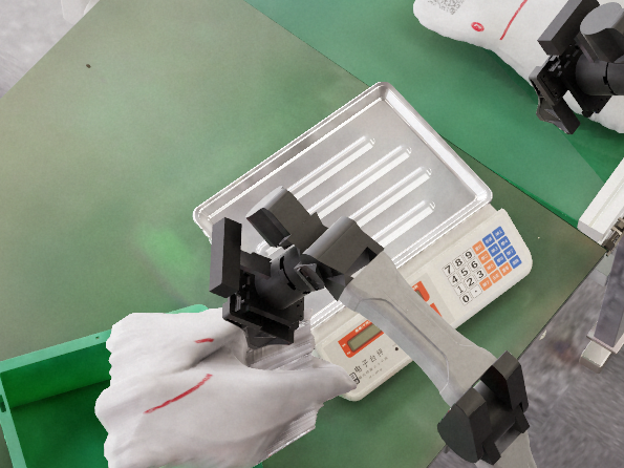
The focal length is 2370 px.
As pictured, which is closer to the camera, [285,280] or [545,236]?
[285,280]

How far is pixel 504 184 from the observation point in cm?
325.2

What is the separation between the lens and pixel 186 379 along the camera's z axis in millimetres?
2852

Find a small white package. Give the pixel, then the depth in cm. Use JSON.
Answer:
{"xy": [176, 413], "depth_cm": 284.7}

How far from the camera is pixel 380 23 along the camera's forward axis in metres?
3.459

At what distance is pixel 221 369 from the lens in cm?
286.6

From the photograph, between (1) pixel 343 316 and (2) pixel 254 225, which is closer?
(2) pixel 254 225

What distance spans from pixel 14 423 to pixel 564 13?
0.884 metres

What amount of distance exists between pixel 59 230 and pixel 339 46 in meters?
0.518

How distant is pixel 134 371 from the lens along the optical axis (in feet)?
9.484

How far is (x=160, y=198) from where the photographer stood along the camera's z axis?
3238 millimetres

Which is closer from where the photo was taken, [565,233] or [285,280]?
[285,280]

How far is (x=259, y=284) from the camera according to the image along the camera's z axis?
280.0 cm

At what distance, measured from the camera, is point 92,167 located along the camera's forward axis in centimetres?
326.0

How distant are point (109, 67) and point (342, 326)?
1.819ft

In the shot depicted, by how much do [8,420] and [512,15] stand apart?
3.108ft

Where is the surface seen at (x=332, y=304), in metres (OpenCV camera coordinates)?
(0.027, 0.092, 3.068)

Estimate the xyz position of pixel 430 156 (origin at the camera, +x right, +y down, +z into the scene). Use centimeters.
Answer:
(15.9, -10.3, 317.5)
